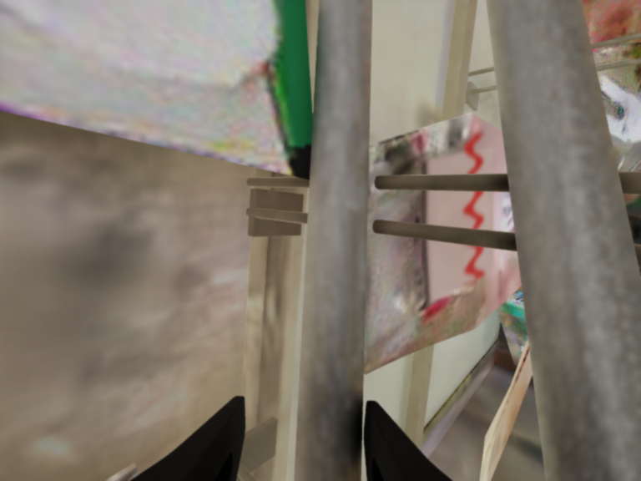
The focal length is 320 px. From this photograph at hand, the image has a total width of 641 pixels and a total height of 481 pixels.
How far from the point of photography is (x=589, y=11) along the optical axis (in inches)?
27.88

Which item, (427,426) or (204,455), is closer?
(204,455)

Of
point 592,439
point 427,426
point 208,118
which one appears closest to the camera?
point 592,439

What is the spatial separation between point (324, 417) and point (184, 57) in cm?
9.8

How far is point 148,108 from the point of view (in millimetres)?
66

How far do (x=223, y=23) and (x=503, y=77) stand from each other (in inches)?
2.58

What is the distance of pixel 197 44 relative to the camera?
7.2cm

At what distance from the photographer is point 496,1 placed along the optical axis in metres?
0.069

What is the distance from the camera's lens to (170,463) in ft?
0.203

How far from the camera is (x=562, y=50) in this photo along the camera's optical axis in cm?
6.0

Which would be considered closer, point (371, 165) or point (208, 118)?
point (208, 118)

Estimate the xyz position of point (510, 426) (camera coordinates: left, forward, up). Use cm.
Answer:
(-11.3, 19.0, -11.1)

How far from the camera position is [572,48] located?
60 millimetres

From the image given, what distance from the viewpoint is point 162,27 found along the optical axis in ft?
0.216

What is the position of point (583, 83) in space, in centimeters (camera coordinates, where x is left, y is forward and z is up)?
(-4.9, 5.9, 2.9)

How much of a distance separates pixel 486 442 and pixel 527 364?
0.307ft

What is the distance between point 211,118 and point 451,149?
0.106 meters
